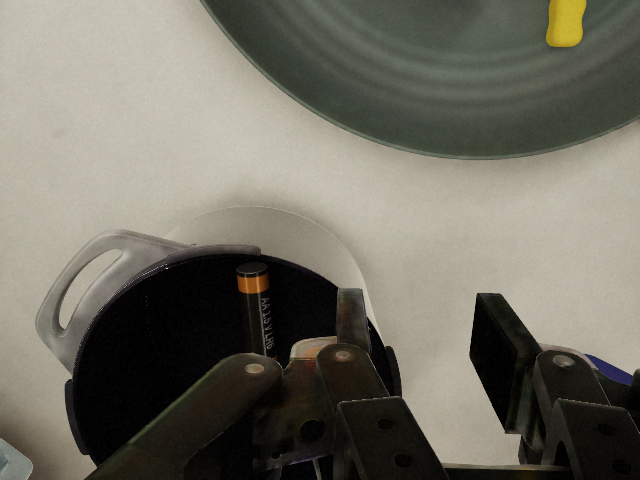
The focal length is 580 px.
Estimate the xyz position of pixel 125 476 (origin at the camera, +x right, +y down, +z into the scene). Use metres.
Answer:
(-0.029, 0.035, 0.087)

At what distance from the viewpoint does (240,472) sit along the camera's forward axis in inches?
4.14

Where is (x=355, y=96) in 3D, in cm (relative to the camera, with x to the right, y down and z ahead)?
(1.4, -5.8, 23.4)

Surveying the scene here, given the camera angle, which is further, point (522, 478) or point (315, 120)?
point (315, 120)

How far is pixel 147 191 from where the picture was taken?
0.863 ft

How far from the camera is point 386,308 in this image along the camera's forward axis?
0.285 m

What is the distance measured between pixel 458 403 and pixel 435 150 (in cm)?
14.6

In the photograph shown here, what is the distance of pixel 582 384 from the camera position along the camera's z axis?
0.115m

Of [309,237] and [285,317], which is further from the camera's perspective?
[285,317]

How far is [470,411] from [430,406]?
0.071 feet

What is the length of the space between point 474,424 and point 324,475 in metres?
0.213

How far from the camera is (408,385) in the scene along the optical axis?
0.299 m

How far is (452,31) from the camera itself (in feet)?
0.783

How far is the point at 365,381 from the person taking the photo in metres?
0.113

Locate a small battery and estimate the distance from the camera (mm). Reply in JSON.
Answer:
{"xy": [255, 293], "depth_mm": 261}

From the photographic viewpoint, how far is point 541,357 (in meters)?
0.125

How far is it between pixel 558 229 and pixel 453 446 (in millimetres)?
128
